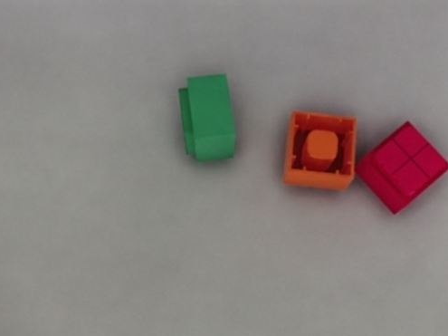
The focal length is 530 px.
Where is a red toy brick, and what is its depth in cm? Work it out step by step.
Location: (404, 154)
Opposite edges: (372, 191), (429, 143)
Size in pixels = sqrt((429 - 372)^2 + (191 - 143)^2) = 75 px
Real size: about 3.7 cm
Depth = focal length * real size / size in pixels = 530 * 3.7 / 75 = 26.1 cm
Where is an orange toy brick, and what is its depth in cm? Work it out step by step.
Location: (307, 158)
Opposite edges: (316, 187), (324, 114)
Size in pixels = sqrt((324 - 316)^2 + (187 - 114)^2) = 73 px
Real size: about 3.7 cm
Depth = focal length * real size / size in pixels = 530 * 3.7 / 73 = 26.9 cm
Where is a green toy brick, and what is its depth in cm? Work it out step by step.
Location: (214, 105)
Opposite edges: (202, 76), (212, 160)
Size in pixels = sqrt((212 - 202)^2 + (160 - 76)^2) = 85 px
Real size: about 4.3 cm
Depth = focal length * real size / size in pixels = 530 * 4.3 / 85 = 26.8 cm
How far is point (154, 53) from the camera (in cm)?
29.2
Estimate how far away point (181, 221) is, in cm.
26.9
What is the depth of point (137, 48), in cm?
29.2
